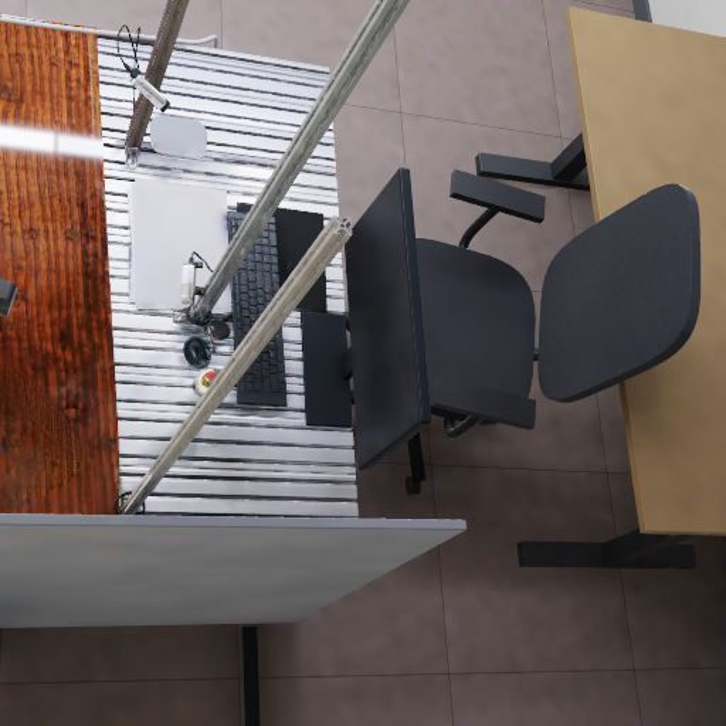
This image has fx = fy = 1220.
| more distant: the black mouse at pixel (197, 350) or point (548, 549) | point (548, 549) |
| lens-to-pale rectangular sheet at pixel (129, 285) distance | 8.6 feet |
| nearer the camera, point (401, 180) or the grey rounded plate at pixel (187, 135) | point (401, 180) |
| the computer monitor at pixel (375, 316) camera distance | 8.3 feet |
| viewer distance to point (65, 82) | 9.0 feet |
| real distance the grey rounded plate at pixel (187, 135) to the pale rectangular sheet at pixel (129, 285) | 1.4 feet |
| distance from camera to point (92, 124) | 9.0 feet |
| point (145, 562) distance from lens | 7.9 feet |
